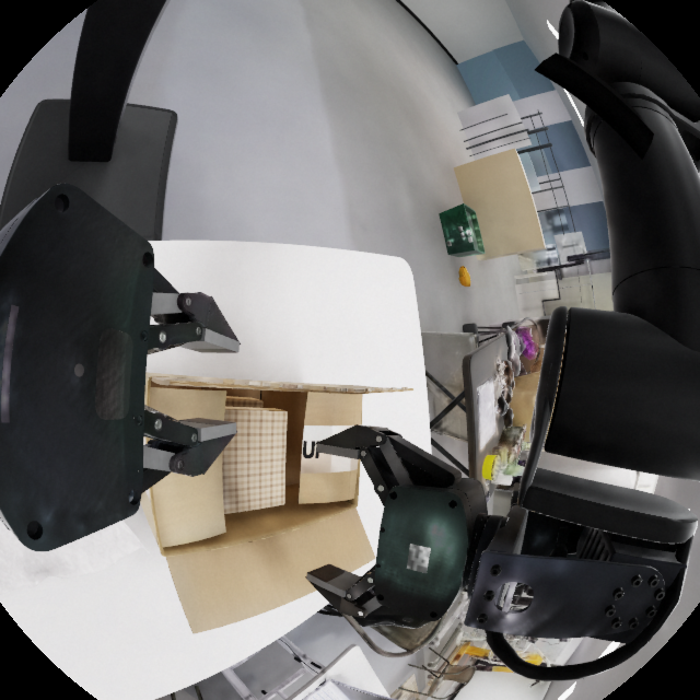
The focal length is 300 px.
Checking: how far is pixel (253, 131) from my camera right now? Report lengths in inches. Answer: 47.1
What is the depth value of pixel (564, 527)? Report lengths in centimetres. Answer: 13.2
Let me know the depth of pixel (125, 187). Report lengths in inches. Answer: 24.2
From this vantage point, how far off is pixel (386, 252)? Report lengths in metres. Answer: 1.953
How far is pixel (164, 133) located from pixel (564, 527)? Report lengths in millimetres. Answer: 1260
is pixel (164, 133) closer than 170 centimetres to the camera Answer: Yes.
